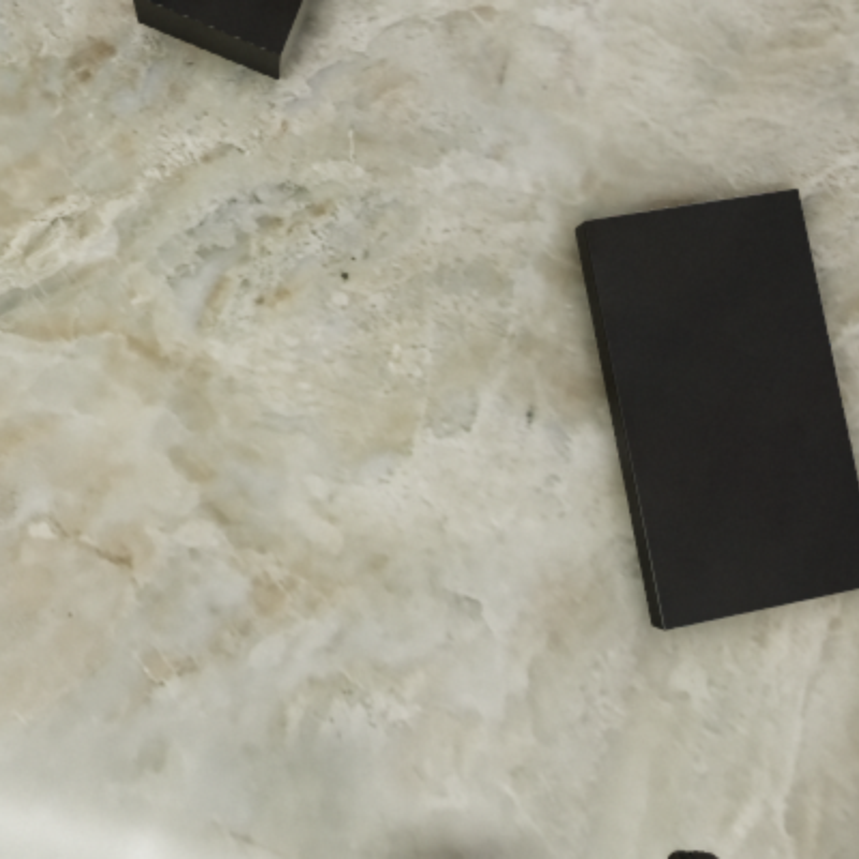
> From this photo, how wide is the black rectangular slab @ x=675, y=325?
The breadth of the black rectangular slab @ x=675, y=325 is about 8.2 centimeters.
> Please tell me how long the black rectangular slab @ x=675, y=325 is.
Based on the photo, the length of the black rectangular slab @ x=675, y=325 is estimated at 14.0 centimeters.
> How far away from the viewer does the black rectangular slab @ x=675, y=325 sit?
The image puts the black rectangular slab @ x=675, y=325 at a depth of 28.6 centimeters.
